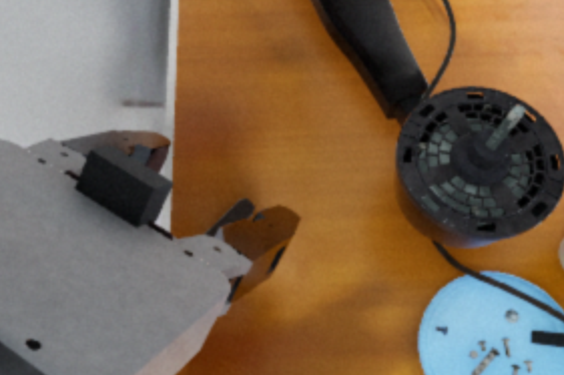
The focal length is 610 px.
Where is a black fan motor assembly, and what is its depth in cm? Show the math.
Position in the image: (498, 193)
Edges: (479, 86), (479, 246)
Apparent size = 246 − 86 = 160 px
Physical size ≈ 12.9 cm
Distance = focal length × physical size / apparent size = 610 × 12.9 / 160 = 49.2 cm
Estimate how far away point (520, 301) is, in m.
0.511
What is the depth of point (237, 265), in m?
0.321
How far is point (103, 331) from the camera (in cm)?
21.5
